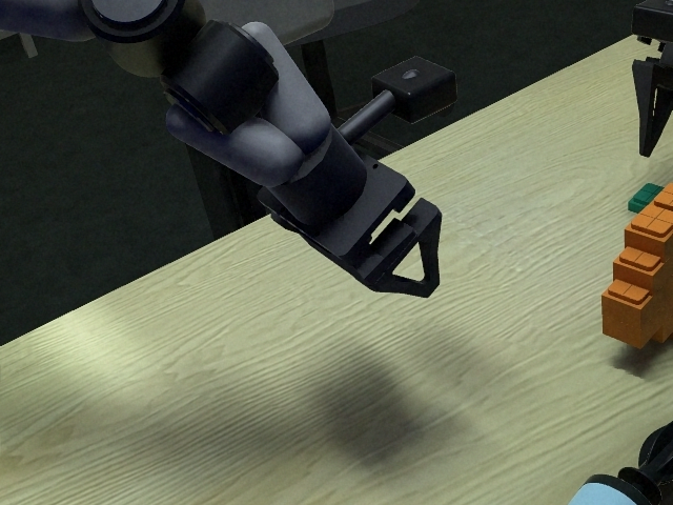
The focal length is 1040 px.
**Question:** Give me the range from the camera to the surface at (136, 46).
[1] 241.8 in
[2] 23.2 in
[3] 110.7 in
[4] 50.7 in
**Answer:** 2

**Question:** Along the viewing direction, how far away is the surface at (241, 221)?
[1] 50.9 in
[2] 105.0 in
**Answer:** 1

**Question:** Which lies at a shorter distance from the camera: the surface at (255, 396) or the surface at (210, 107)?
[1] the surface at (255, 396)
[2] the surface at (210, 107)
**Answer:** 2

